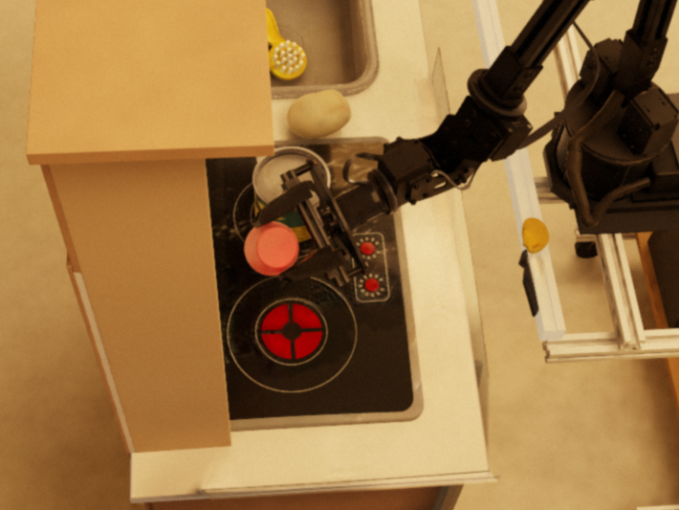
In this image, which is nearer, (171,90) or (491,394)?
(171,90)

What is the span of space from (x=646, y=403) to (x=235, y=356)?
92.6cm

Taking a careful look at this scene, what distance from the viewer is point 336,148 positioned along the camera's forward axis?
105.2cm

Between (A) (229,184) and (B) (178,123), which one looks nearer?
(B) (178,123)

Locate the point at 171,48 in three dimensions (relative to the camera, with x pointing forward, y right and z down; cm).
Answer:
(55.5, -8.1, -10.0)

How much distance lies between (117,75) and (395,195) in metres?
0.387

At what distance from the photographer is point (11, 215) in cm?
179.3

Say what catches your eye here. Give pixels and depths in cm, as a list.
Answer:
- red cup (269, 252): 86.7 cm

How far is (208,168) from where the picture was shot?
103.4 centimetres

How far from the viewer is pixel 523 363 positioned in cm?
170.9

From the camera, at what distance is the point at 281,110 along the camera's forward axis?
42.35 inches

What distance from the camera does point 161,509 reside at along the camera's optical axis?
3.409ft

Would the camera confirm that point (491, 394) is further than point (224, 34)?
Yes

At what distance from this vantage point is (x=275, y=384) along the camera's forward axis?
93.3 centimetres

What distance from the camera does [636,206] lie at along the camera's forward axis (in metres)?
1.069

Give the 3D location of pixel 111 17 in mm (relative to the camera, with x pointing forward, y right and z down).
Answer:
(562, -112, -116)

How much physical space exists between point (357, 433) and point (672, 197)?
1.264ft

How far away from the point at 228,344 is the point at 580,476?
2.748 feet
